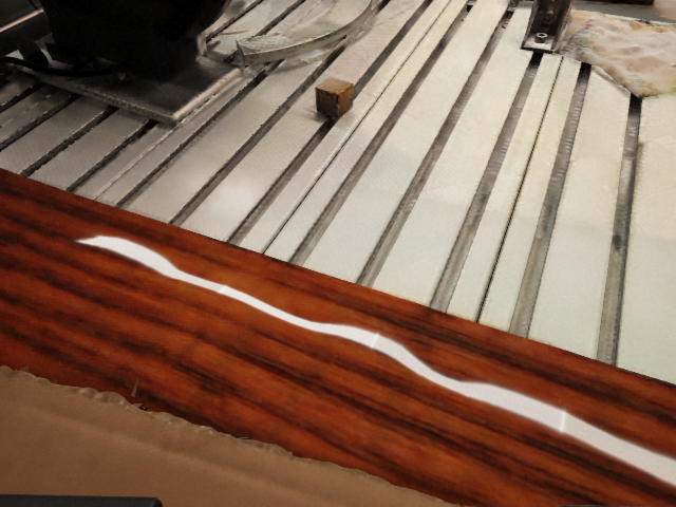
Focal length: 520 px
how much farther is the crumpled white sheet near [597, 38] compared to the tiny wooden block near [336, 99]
7.6 centimeters
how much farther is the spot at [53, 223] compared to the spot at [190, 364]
6.7 centimeters
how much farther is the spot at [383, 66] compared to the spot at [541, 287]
16.4 centimeters
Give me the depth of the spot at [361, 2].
49.1 centimeters
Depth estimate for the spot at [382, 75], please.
42.1 centimeters
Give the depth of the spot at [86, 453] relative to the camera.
20.5 centimeters
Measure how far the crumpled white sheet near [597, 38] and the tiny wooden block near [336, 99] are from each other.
24.7 centimeters
